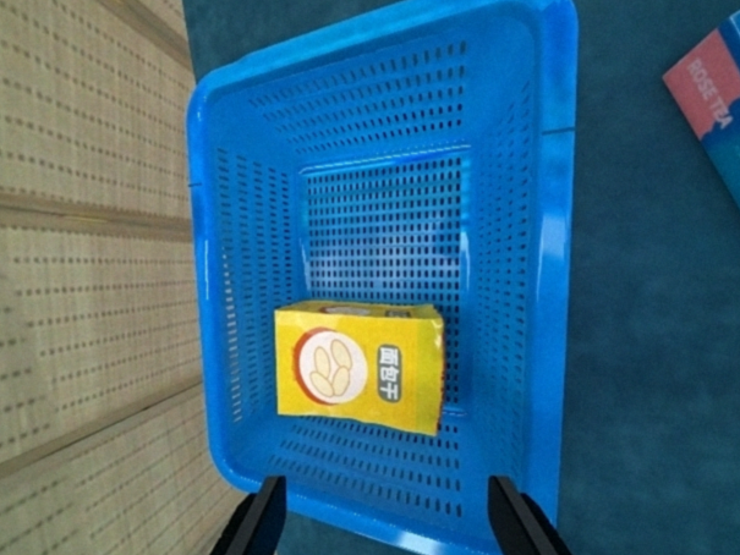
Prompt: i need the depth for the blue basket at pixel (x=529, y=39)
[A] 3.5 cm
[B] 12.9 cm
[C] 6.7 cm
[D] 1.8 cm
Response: B

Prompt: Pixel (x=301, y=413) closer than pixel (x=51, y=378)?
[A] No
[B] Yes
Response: B

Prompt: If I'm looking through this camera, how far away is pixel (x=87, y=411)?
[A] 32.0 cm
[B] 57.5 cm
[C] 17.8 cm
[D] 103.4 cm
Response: B

